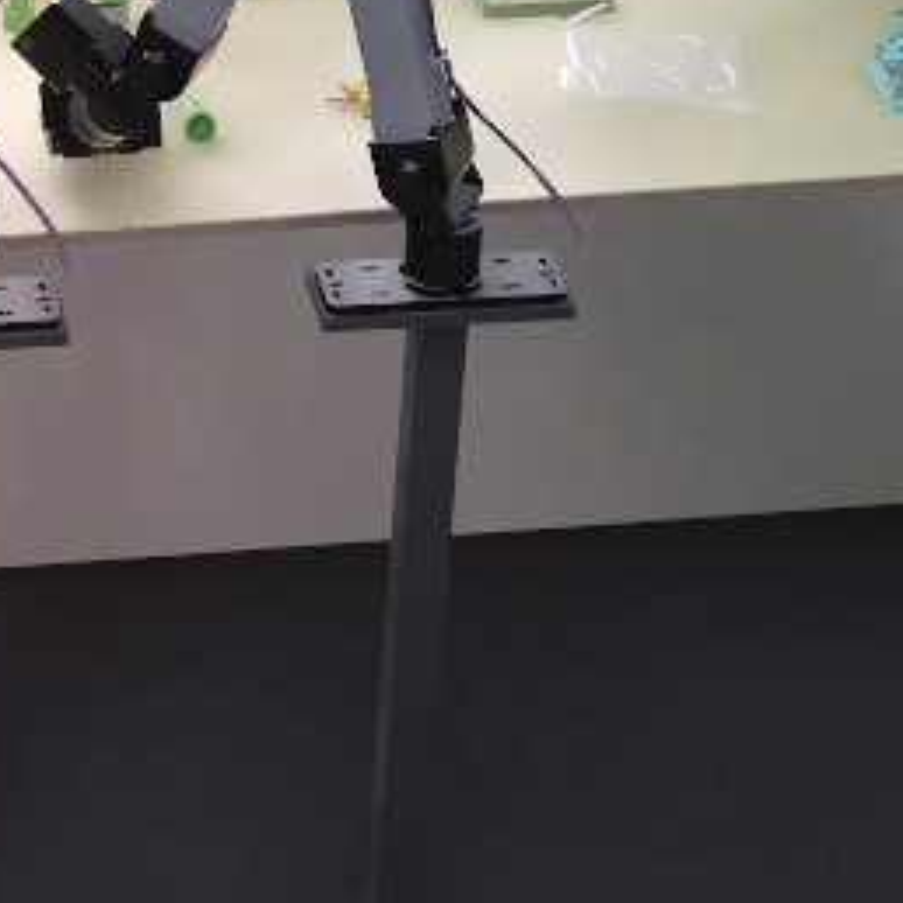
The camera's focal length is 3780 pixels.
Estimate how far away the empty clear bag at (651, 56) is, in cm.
343.4
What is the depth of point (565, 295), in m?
3.101
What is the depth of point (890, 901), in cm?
362.8
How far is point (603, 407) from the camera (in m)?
4.082
